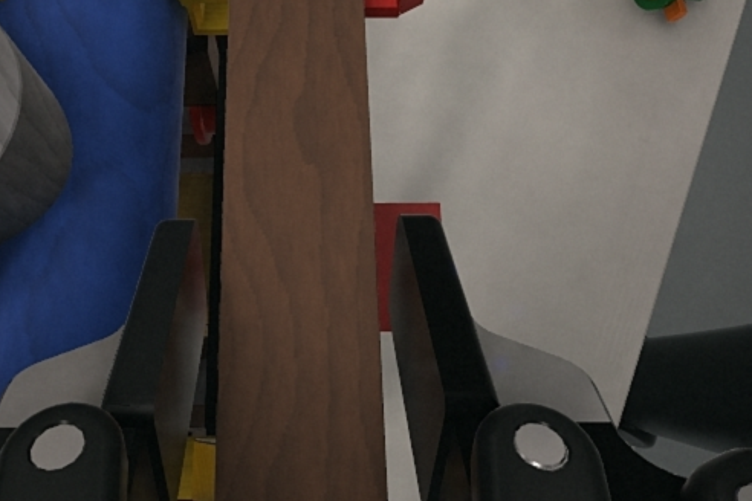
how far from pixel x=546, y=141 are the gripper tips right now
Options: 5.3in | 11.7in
11.7in
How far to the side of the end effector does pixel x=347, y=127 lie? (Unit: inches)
Right by 0.3in.
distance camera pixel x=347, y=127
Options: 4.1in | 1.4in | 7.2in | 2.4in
4.1in
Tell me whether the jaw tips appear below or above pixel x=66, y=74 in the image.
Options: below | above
below
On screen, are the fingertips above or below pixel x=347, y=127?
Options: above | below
below
